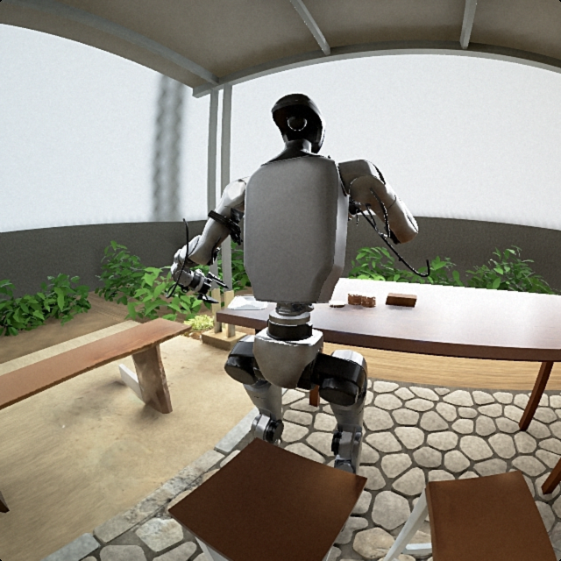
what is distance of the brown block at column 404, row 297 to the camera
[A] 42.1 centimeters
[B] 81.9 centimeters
B
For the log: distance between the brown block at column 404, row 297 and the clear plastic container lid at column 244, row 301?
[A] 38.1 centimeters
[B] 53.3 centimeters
B
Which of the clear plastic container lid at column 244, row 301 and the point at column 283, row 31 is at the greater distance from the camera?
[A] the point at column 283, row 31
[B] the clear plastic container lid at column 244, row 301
A
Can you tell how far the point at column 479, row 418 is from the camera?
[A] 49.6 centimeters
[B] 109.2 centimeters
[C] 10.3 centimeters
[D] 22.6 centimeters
B
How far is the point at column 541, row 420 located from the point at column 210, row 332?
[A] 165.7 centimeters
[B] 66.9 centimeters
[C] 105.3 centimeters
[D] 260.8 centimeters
D
